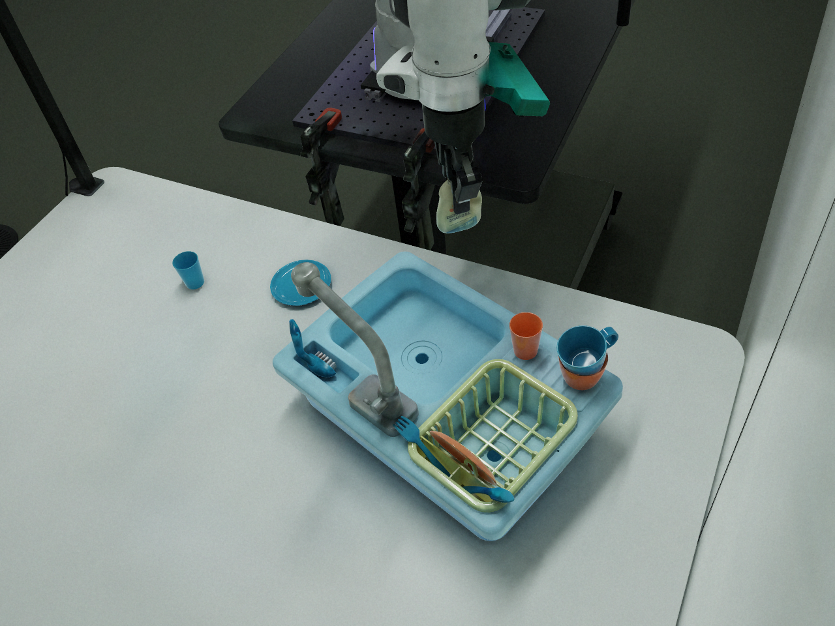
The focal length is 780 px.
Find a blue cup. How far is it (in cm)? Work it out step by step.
Position in the image: (580, 355)
Opposite edges: (556, 348), (606, 351)
Apparent size = sqrt((606 - 556)^2 + (351 - 348)^2) = 50 px
Actual size: about 5.8 cm
Distance = focal length * actual size / apparent size = 780 * 5.8 / 50 = 90.5 cm
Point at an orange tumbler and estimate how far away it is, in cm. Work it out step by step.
Position in the image: (528, 334)
Opposite edges: (526, 312), (526, 359)
Apparent size = 359 - 312 = 47 px
Actual size: about 6.2 cm
Distance = focal length * actual size / apparent size = 780 * 6.2 / 47 = 102.9 cm
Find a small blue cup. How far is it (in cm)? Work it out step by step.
Position in the image: (187, 270)
Opposite edges: (181, 252), (198, 287)
Apparent size = sqrt((198 - 181)^2 + (287 - 252)^2) = 39 px
Actual size: about 6.3 cm
Distance = focal length * actual size / apparent size = 780 * 6.3 / 39 = 126.0 cm
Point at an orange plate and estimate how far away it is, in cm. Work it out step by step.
Position in the image: (450, 447)
Opposite edges: (431, 431), (495, 478)
Apparent size = sqrt((495 - 431)^2 + (478 - 431)^2) = 79 px
Actual size: about 9.0 cm
Distance = focal length * actual size / apparent size = 780 * 9.0 / 79 = 88.9 cm
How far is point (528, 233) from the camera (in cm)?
193.4
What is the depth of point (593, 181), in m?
2.035
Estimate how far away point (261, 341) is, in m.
1.191
